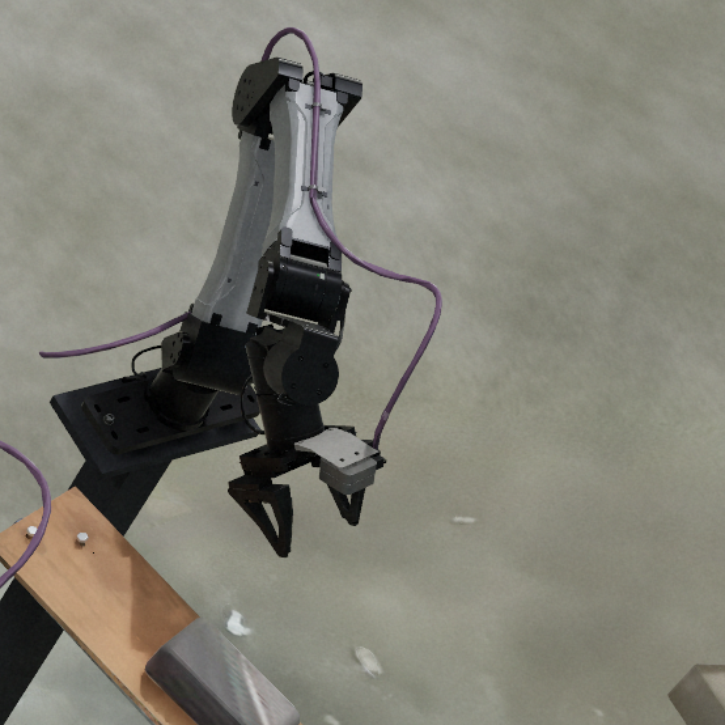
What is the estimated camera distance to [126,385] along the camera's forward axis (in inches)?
158.13

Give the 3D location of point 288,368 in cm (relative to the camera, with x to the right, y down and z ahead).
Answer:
(-6.9, 0.6, 361.2)

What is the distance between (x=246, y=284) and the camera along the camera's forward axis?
12.697 feet

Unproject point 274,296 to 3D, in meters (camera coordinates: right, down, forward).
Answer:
(-0.084, -0.063, 3.675)

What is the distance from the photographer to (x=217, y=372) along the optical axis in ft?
12.714

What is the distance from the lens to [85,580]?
146.97 inches

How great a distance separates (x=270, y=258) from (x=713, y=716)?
0.675 metres

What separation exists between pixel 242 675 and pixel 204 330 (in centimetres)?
38.2

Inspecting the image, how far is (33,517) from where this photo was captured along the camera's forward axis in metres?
3.755

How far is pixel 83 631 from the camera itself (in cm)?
369.0

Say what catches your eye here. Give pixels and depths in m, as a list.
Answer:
- grey block [244, 716]: 3.644 m

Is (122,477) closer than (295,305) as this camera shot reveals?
No

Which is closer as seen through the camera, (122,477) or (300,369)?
(300,369)

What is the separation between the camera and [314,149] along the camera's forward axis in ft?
12.294

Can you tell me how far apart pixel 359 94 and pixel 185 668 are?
59.7cm

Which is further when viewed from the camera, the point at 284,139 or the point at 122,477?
the point at 122,477

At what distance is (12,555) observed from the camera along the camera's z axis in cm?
371.1

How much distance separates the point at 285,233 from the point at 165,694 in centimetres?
45.5
